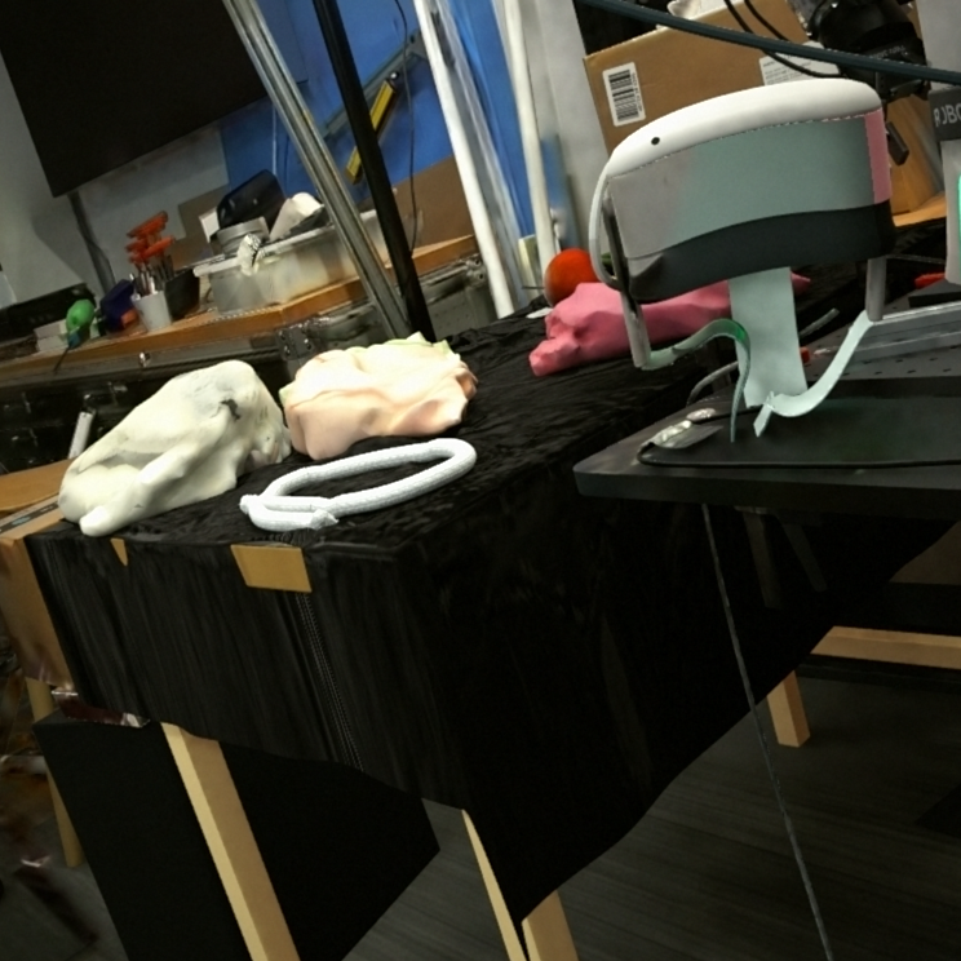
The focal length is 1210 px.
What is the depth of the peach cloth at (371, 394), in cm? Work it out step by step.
Real size: about 18.6 cm
Endpoints: (285, 413), (470, 373)
Apparent size = sqrt((470 - 285)^2 + (413 - 373)^2) = 189 px
Depth = focal length * real size / apparent size = 1210 * 18.6 / 189 = 119.1 cm
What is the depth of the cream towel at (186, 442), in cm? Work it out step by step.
Real size: about 24.6 cm
Endpoints: (62, 514), (270, 395)
Apparent size = sqrt((270 - 62)^2 + (514 - 395)^2) = 240 px
Depth = focal length * real size / apparent size = 1210 * 24.6 / 240 = 124.0 cm
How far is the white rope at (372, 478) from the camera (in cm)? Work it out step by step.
Real size: about 18.8 cm
Endpoints: (251, 518), (471, 446)
Apparent size = sqrt((471 - 251)^2 + (518 - 446)^2) = 231 px
Depth = focal length * real size / apparent size = 1210 * 18.8 / 231 = 98.5 cm
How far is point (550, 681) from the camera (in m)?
0.913
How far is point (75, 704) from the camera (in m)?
1.797
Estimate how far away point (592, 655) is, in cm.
94.3
